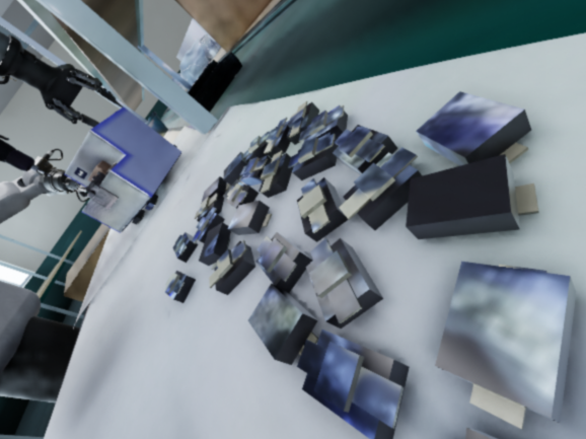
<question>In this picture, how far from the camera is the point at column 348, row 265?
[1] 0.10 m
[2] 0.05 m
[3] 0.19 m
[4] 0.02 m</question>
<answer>1</answer>
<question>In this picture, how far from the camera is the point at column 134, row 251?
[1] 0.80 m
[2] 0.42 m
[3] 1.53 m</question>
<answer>2</answer>
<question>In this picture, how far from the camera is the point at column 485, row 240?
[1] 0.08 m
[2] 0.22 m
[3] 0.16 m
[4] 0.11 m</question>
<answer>1</answer>
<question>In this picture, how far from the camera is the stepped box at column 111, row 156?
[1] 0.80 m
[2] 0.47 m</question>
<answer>2</answer>
